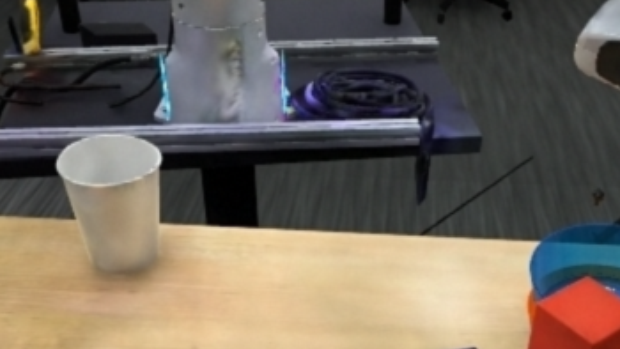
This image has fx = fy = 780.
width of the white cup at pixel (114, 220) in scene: 64 mm
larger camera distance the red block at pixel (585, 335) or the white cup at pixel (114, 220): the white cup
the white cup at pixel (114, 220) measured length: 111 mm
